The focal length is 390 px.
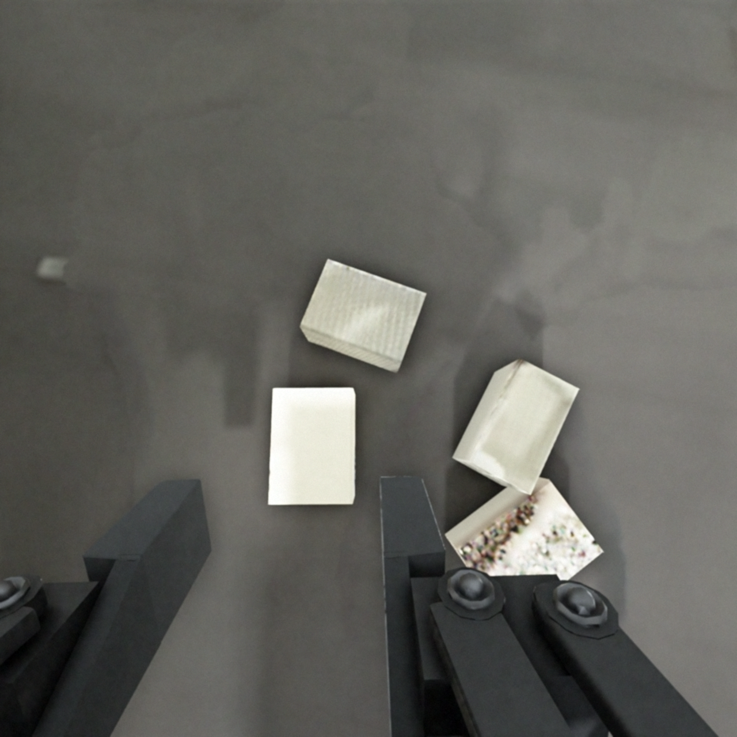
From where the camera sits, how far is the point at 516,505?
0.266 feet

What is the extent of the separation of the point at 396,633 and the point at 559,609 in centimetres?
1.8

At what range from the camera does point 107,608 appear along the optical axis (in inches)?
1.83

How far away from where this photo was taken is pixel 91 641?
4.4 cm

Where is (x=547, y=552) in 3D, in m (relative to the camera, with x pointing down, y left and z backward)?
(0.037, -0.036, -0.079)

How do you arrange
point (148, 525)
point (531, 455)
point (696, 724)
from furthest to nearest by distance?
1. point (531, 455)
2. point (148, 525)
3. point (696, 724)

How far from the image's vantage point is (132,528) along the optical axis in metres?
0.057

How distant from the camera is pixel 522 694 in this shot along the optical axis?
3.1 cm

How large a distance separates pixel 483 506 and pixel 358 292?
5.8 cm

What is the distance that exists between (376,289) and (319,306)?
1.3cm

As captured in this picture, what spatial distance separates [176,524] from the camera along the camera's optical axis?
6.0 centimetres

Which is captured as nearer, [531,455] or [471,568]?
[471,568]

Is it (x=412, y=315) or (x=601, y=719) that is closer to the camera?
(x=601, y=719)

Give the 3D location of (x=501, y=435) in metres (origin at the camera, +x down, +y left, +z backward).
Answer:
(0.014, -0.027, -0.080)

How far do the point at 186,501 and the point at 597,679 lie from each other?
5.8cm

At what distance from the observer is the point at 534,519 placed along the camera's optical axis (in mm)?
80

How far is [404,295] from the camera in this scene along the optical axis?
8.9cm
